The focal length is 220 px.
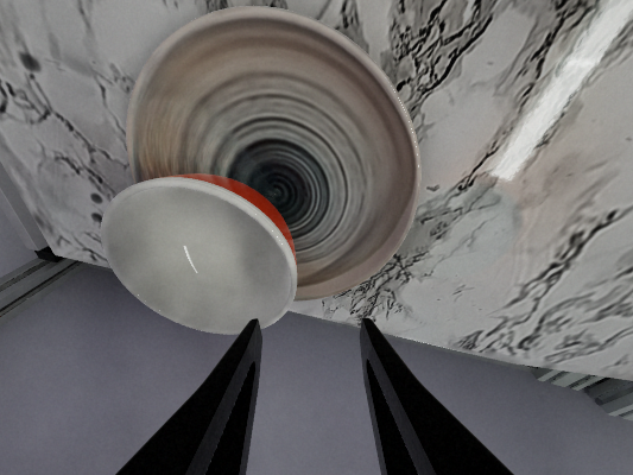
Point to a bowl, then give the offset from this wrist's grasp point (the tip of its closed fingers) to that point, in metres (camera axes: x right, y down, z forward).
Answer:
[220, 283], offset (-0.079, 0.000, 0.090)

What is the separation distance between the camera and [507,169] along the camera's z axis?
0.151 m

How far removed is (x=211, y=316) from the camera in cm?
17.0

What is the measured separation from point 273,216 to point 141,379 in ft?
0.763

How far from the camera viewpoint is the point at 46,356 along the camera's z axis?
0.213 meters

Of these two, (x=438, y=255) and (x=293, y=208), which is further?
(x=438, y=255)

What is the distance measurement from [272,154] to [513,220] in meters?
0.181

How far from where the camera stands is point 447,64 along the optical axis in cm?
12.5

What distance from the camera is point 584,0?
0.356ft

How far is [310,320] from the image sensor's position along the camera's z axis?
0.317 meters

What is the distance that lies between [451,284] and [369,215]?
110 millimetres

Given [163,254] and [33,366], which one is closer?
[163,254]

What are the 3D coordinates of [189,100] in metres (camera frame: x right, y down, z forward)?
(-0.079, -0.084, 0.136)

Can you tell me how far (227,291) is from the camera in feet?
0.610

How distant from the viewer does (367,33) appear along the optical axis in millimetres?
121

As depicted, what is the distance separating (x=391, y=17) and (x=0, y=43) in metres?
0.243

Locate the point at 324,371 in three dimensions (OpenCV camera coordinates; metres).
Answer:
(0.009, 0.158, 0.264)

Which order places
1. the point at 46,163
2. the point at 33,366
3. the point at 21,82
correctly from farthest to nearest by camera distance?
the point at 33,366
the point at 46,163
the point at 21,82
